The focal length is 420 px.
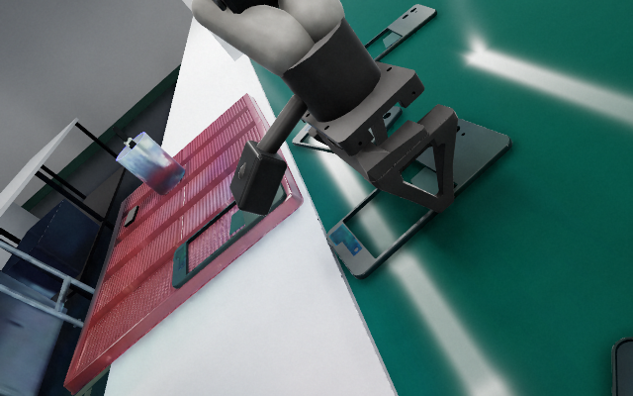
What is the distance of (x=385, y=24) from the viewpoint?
0.67 meters

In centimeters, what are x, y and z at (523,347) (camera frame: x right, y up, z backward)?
(11.0, -7.9, -22.4)

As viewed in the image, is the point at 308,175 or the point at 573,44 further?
the point at 308,175

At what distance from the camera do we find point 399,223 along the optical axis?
0.35 meters

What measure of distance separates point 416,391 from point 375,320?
0.06m

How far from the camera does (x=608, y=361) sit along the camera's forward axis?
197 mm

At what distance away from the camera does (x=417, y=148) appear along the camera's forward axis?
10.13 inches

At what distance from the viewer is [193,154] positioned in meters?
0.78

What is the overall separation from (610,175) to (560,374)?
0.422 feet

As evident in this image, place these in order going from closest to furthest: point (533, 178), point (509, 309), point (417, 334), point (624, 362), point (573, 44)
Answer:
point (624, 362) → point (509, 309) → point (417, 334) → point (533, 178) → point (573, 44)

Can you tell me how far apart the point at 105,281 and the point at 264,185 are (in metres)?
0.46

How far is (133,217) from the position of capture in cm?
71.8

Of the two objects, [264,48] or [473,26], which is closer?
[264,48]

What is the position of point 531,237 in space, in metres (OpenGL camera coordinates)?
(0.134, -0.024, -0.264)

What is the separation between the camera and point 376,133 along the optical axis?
0.37m

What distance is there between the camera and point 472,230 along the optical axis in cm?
29.6

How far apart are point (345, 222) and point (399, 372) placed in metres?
0.15
